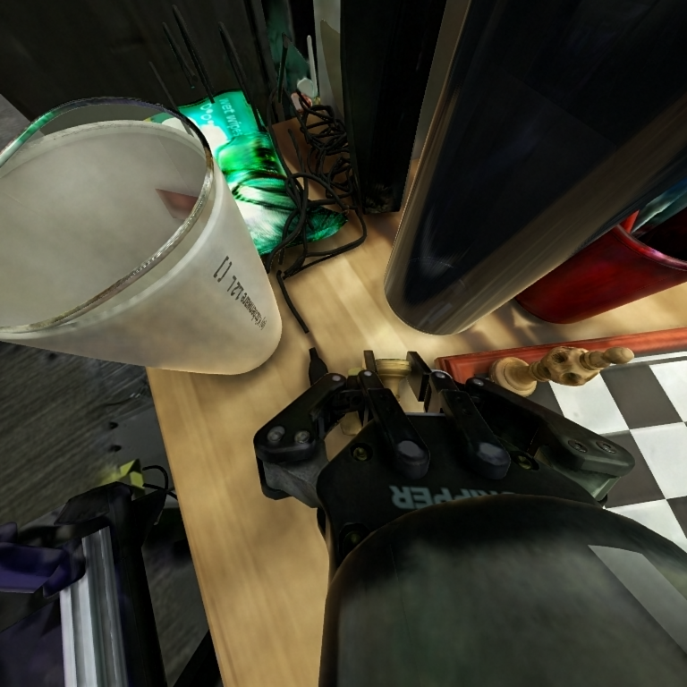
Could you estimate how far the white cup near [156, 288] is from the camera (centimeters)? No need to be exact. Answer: ~6 centimeters
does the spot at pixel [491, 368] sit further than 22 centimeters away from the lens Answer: no
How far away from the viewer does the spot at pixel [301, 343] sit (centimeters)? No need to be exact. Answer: ~18 centimeters
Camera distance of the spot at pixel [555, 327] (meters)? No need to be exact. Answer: ~0.19 meters
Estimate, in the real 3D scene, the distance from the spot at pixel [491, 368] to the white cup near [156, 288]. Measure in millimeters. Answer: ~189 millimeters
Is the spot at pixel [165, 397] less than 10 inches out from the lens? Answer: yes
